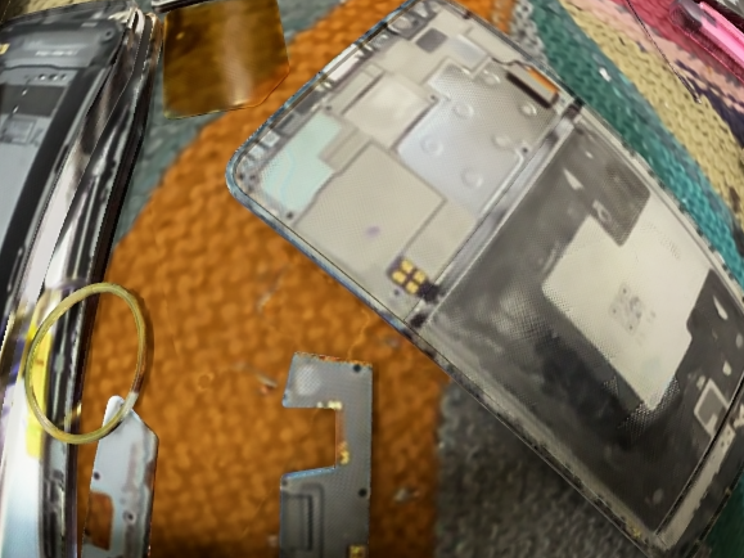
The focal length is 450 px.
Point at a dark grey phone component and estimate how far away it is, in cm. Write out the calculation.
Position in the image: (332, 521)
Edge pixels: (280, 502), (369, 505)
Span in the image = sqrt((369 - 280)^2 + (505 - 502)^2) = 89 px
True span: about 1.7 cm
Depth = focal length * true span / span in the image = 450 * 1.7 / 89 = 8.6 cm
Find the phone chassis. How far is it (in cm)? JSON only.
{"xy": [681, 377], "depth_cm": 8.5}
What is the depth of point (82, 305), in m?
0.080
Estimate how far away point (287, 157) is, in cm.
8.4
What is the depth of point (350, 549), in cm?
8.2
